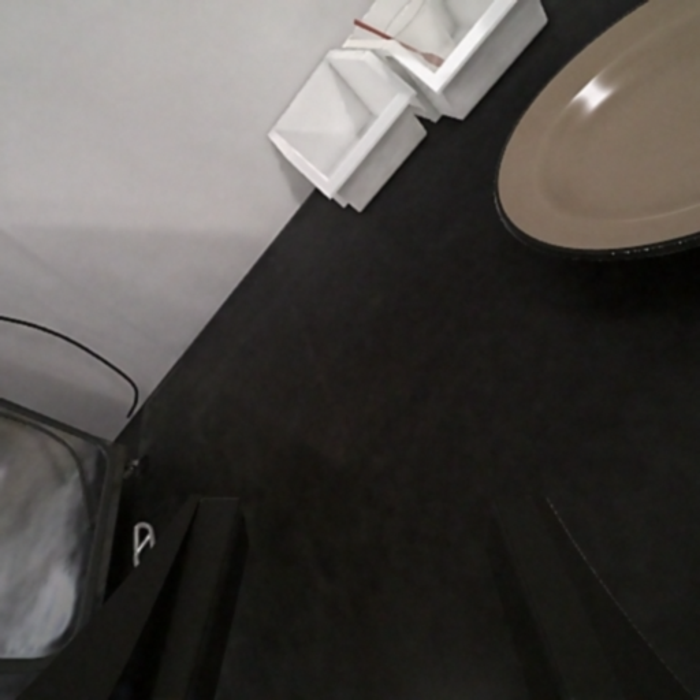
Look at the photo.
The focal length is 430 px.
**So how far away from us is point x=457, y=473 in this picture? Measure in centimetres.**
The depth is 30.9 cm.

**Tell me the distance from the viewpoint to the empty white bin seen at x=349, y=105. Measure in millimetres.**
I'd estimate 703 mm.

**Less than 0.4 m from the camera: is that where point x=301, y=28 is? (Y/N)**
N

